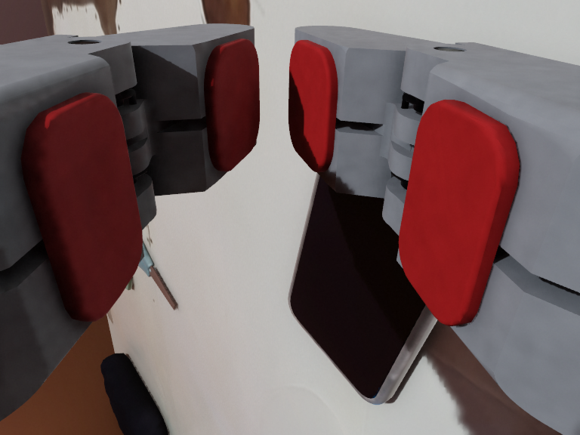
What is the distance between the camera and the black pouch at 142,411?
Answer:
Approximately 27.1in.
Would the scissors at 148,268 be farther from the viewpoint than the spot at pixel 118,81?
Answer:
Yes.
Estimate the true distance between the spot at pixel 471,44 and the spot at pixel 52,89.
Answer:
Approximately 3.1in.
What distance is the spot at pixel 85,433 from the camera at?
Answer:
Approximately 32.7in.
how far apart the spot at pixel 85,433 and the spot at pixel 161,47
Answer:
Approximately 37.4in.
